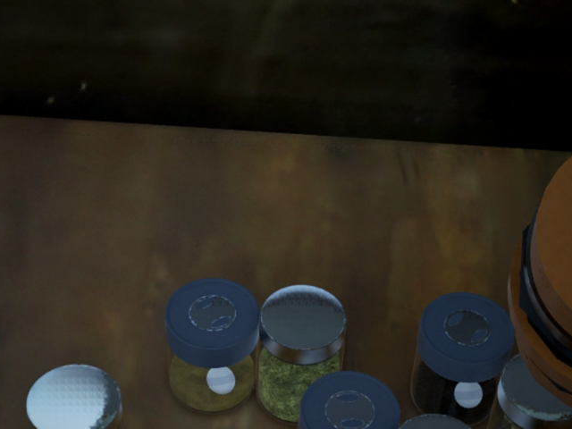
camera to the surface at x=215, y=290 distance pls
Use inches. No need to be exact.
48 inches.
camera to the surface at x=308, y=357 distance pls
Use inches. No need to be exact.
46 inches.
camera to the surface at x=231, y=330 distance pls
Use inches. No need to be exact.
47 inches.
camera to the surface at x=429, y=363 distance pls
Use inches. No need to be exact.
47 inches.
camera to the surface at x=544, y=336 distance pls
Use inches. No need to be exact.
24 inches.
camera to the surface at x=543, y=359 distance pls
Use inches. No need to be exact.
23 inches.
